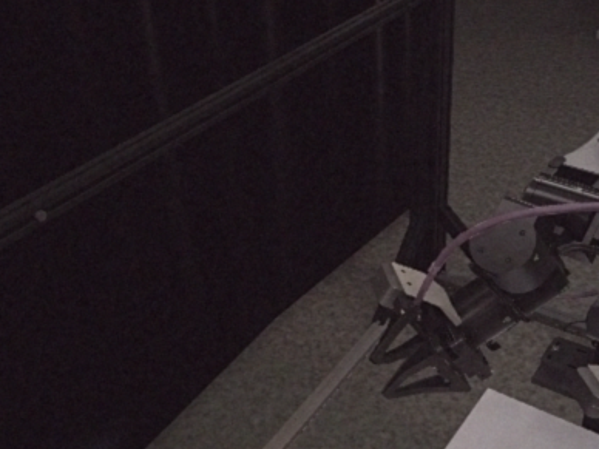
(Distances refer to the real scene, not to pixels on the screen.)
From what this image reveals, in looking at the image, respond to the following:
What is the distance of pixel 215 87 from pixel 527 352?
1143 millimetres

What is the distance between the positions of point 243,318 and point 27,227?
1.098 metres

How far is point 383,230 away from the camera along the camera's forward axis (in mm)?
2635

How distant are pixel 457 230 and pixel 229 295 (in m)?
0.715

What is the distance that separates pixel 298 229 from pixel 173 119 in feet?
3.228

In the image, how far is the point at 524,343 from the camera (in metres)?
2.107

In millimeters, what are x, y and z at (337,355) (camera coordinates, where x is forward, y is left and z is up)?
(2122, -109, -380)

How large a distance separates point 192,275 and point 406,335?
71.3 centimetres

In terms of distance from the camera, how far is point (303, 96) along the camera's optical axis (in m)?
1.995

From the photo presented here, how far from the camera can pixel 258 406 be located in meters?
1.981

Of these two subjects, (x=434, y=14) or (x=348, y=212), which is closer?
(x=434, y=14)

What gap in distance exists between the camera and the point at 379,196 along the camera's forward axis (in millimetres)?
2443

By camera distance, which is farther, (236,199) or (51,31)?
(236,199)

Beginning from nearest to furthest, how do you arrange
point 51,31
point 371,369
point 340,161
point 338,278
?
point 51,31 < point 371,369 < point 340,161 < point 338,278

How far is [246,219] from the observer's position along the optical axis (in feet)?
6.348

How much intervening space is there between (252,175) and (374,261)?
742mm

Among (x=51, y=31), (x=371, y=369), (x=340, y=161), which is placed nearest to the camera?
(x=51, y=31)

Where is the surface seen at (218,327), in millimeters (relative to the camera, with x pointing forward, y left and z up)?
(1971, 219, -280)

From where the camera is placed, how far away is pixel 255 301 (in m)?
2.078

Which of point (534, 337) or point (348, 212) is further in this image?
point (348, 212)

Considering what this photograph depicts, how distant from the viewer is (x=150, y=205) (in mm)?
1607

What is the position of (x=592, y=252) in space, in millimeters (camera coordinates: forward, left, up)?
(669, -263, -25)

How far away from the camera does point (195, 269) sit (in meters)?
1.826
